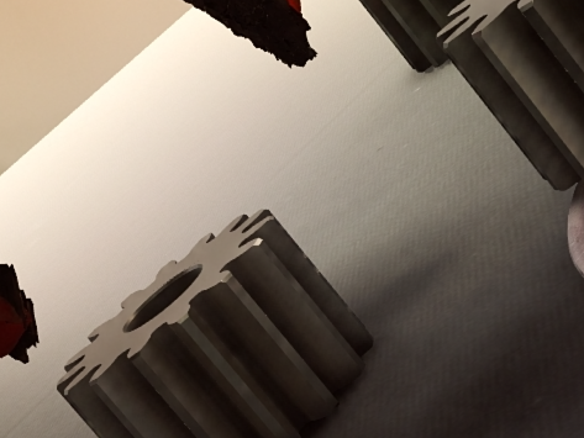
Straight-line distance, the spot at (342, 394) to the metal gear located at (216, 388): 1.9 centimetres.
For the metal gear located at (216, 388) versus the spot at (138, 174), the deeper object is the spot at (138, 174).
The spot at (100, 290) has a depth from the camera of 46.5 centimetres.
Relative to the camera, the spot at (263, 253) sits at a depth of 25.4 centimetres.
